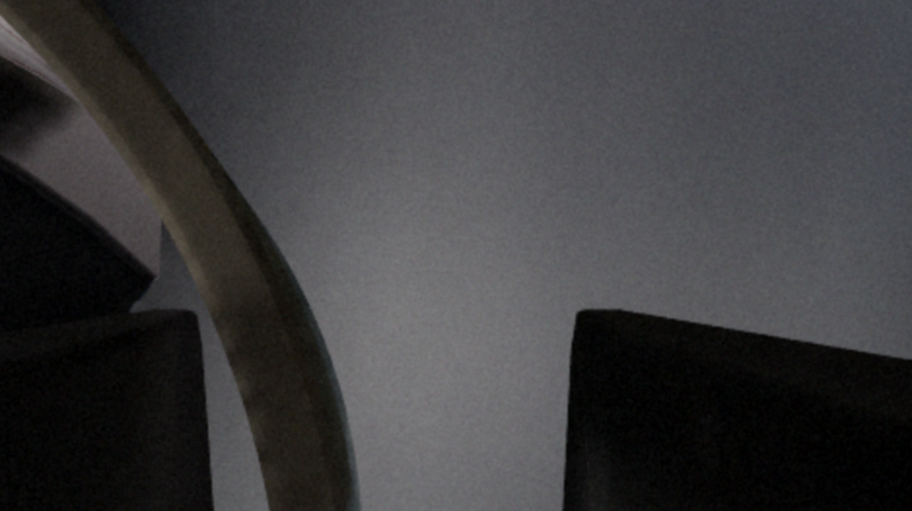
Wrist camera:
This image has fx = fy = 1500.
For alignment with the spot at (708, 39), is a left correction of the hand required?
nope
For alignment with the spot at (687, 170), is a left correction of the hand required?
nope
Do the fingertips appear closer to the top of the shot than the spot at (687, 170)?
nope
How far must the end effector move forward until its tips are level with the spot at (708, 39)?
0.078 metres
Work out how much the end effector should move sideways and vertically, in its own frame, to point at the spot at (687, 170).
right 0.029 metres; down 0.012 metres
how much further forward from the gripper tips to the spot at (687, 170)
0.077 metres
